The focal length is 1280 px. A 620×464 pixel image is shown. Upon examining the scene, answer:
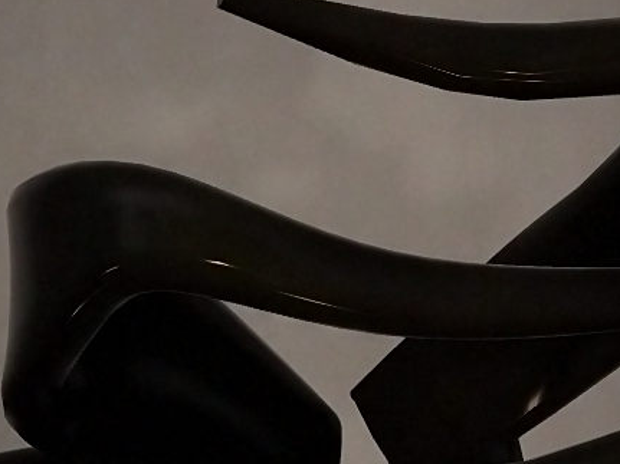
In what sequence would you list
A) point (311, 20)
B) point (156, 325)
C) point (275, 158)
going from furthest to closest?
point (275, 158)
point (156, 325)
point (311, 20)

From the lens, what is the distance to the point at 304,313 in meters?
0.073

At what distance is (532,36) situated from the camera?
7.6 cm

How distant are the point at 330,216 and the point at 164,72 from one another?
0.131 ft

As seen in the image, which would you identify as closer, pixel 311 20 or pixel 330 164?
pixel 311 20

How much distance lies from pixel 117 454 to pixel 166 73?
5.04 inches

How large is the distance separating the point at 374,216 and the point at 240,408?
13.1 centimetres

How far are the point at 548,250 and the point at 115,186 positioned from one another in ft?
0.135

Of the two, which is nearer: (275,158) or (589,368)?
(589,368)

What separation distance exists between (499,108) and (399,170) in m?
0.021

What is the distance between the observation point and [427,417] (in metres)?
0.109

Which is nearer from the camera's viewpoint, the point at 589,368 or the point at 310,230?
the point at 310,230

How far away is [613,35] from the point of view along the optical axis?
0.076 m

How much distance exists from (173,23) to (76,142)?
25 mm

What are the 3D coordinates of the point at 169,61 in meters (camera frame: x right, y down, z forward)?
(-0.023, -0.028, 0.211)

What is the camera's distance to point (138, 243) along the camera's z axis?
0.233 ft

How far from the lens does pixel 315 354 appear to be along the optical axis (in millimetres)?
237

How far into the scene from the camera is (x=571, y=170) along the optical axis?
9.31 inches

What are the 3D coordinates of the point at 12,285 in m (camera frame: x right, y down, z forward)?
(-0.018, 0.003, 0.077)

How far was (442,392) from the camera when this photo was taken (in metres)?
0.108

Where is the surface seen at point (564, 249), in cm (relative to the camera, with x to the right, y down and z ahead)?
(2.0, 0.1, 9.9)

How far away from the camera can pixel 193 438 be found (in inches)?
3.83

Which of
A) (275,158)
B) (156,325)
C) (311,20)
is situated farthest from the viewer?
(275,158)
